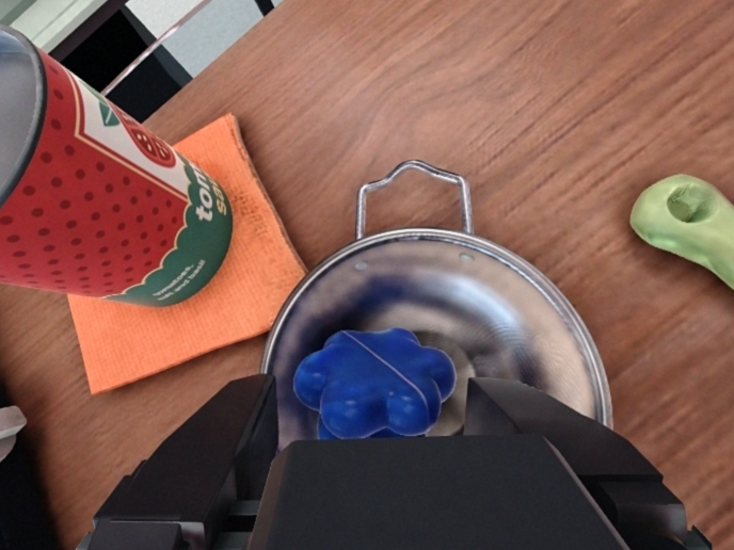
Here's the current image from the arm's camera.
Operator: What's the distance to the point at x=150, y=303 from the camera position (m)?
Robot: Estimated at 0.148 m.
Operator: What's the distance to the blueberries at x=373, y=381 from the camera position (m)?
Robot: Estimated at 0.104 m.
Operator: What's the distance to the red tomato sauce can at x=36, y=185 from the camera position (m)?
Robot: Estimated at 0.084 m.
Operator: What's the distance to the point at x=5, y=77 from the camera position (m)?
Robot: Estimated at 0.098 m.
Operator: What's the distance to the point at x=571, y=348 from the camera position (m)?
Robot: Estimated at 0.107 m.
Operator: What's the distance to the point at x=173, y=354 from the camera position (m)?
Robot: Estimated at 0.153 m.
